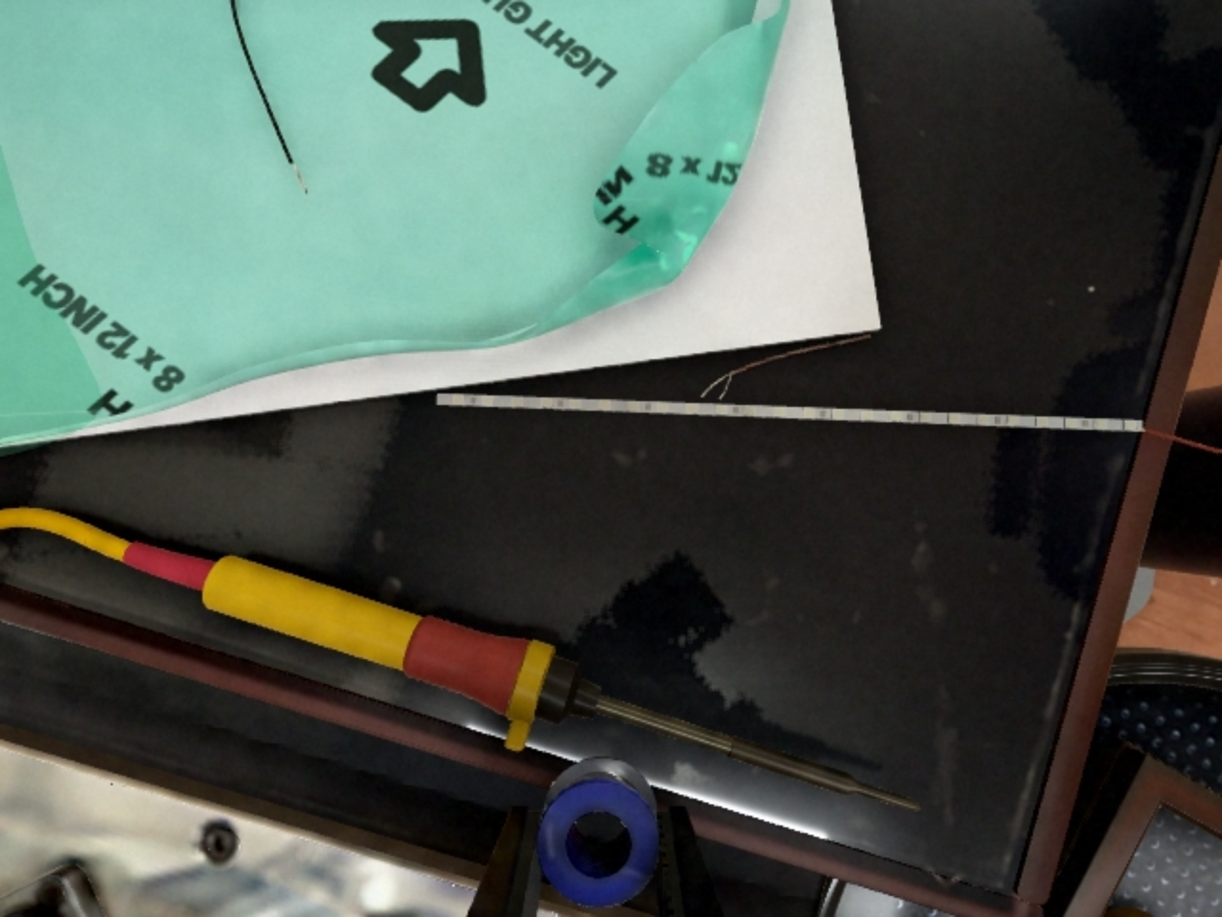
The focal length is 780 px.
Input: How far does the blue hollow cylinder at (583, 883) sit from the yellow soldering iron at (428, 652)? Give it in mm. Answer in JSON.
Output: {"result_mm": 67}
Input: What's the minimum gripper opening that fits around the blue hollow cylinder? Give it in mm. Answer in JSON.
Output: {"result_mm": 29}
Input: Let me check the distance from the led strip at (934, 415) to the soldering iron at (176, 562). Give it in mm. Answer in JSON.
Output: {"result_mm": 214}
